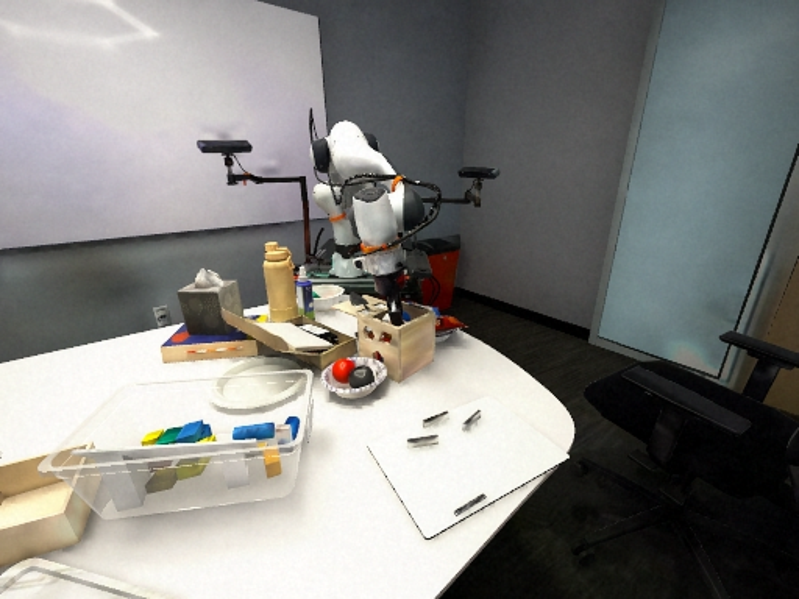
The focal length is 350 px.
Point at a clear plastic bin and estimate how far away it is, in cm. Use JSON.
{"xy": [149, 490], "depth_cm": 49.7}
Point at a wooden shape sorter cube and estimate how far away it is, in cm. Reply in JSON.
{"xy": [415, 336], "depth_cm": 84.1}
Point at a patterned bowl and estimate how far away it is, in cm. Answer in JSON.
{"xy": [328, 379], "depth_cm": 80.7}
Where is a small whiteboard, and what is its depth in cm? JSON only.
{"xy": [470, 454], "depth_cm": 61.9}
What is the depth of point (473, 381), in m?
0.841
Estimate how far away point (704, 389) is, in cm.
118.0
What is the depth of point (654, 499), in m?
1.245
